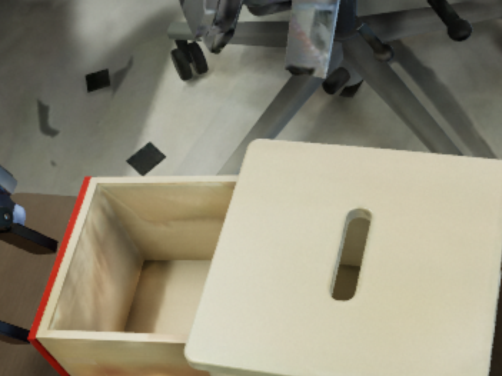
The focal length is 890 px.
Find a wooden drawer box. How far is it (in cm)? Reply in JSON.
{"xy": [169, 270], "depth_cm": 60.0}
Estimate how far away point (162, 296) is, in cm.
58.9
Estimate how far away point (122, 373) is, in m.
0.511
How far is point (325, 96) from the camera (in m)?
1.621
